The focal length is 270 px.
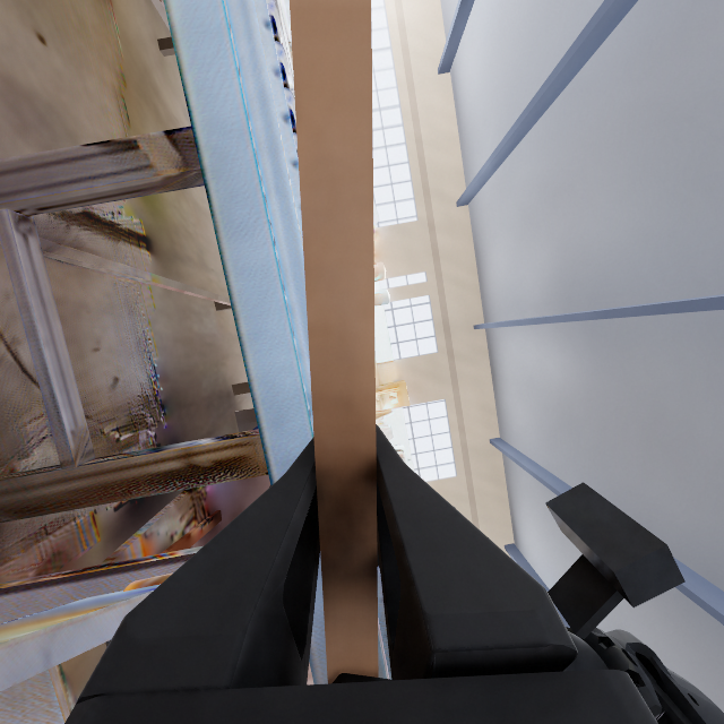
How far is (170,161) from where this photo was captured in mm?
519

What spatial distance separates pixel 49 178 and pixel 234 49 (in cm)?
50.3

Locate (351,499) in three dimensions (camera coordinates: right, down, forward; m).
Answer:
(-0.003, 0.042, 0.083)

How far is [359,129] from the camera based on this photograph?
0.07m

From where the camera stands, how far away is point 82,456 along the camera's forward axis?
23.31 inches

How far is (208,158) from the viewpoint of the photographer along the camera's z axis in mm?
302

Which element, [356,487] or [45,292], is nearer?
[356,487]

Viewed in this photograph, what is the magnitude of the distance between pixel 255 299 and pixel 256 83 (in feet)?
0.79

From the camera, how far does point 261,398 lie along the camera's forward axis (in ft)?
1.05

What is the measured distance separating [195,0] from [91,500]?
33.22 inches

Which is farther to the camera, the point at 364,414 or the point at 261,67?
the point at 261,67

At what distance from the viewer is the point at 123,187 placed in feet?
1.75

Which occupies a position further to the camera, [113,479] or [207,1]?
[113,479]

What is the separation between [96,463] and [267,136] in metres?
0.71

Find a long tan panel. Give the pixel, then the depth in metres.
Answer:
[348,413], 0.078 metres

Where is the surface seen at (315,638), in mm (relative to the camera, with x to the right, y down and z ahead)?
(-59, 348, 344)

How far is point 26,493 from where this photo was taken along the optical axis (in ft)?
1.90

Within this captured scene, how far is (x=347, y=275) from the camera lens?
71mm
